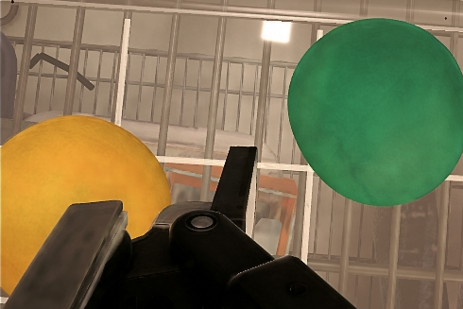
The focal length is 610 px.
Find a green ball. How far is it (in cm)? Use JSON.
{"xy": [385, 97], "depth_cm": 19.4}
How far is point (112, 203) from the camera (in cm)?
11.2
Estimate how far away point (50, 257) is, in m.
0.09
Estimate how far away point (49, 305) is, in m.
0.08
